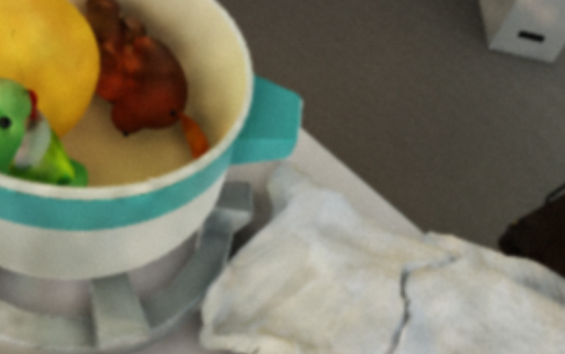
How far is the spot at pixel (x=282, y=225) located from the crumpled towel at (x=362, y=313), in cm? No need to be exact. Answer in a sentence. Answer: I get 5 centimeters.
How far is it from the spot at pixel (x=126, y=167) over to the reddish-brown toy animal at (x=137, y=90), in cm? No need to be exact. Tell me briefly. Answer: Just about 3 centimeters.
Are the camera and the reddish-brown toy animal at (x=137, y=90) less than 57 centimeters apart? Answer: yes
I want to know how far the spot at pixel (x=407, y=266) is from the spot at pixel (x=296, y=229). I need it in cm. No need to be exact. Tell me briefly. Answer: Around 5 centimeters, point to point.
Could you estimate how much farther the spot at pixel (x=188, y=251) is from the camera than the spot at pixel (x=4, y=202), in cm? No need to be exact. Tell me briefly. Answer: 10 centimeters.
